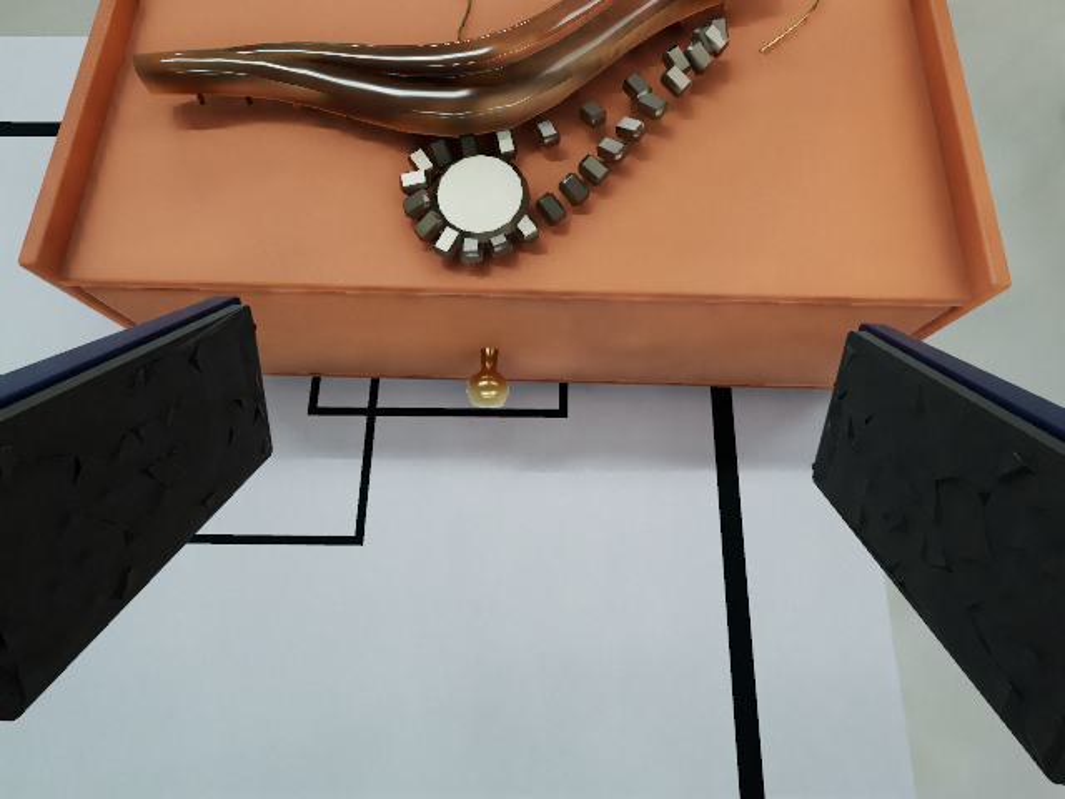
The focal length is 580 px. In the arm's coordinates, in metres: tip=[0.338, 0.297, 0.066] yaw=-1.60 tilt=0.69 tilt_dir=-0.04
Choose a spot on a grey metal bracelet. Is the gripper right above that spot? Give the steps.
Grey metal bracelet: at (495, 203)
Going straight down, the gripper lands at: (538, 496)
Error right in the image ≈ -0.014 m
Error up in the image ≈ 0.063 m
Image right, in the arm's axes = (cos(yaw), sin(yaw)) = (cos(-1.60), sin(-1.60)) = (-0.029, -1.000)
Image up, in the arm's axes = (-sin(yaw), cos(yaw)) = (1.000, -0.029)
Move = error right × image right + error up × image up = -0.014 × (-0.029, -1.000) + 0.063 × (1.000, -0.029) = (0.063, 0.012) m
Goal = tip + move = (0.338, 0.297) + (0.063, 0.012) = (0.401, 0.309) m
Distance to move = √(0.063² + 0.012²) = 0.064 m
Lined up (within 0.02 m)? 0.064 ≥ 0.02, so no
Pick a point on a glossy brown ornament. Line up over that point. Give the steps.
Glossy brown ornament: at (470, 80)
Going straight down, the gripper lands at: (538, 496)
Error right in the image ≈ -0.023 m
Error up in the image ≈ 0.095 m
Image right, in the arm's axes = (cos(yaw), sin(yaw)) = (cos(-1.60), sin(-1.60)) = (-0.029, -1.000)
Image up, in the arm's axes = (-sin(yaw), cos(yaw)) = (1.000, -0.029)
Move = error right × image right + error up × image up = -0.023 × (-0.029, -1.000) + 0.095 × (1.000, -0.029) = (0.096, 0.020) m
Goal = tip + move = (0.338, 0.297) + (0.096, 0.020) = (0.434, 0.317) m
Distance to move = √(0.096² + 0.020²) = 0.098 m
Lined up to begin with (within 0.02 m)? 0.098 ≥ 0.02, so no
